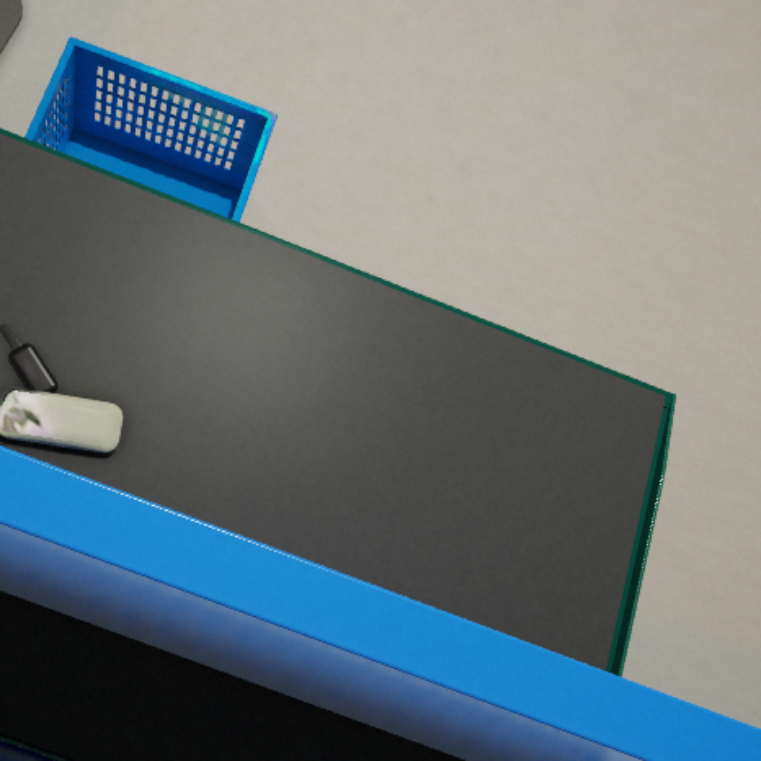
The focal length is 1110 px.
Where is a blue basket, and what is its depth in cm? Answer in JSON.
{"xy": [172, 173], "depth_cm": 196.4}
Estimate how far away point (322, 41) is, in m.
2.111
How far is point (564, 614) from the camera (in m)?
0.937
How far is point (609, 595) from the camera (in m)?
0.950
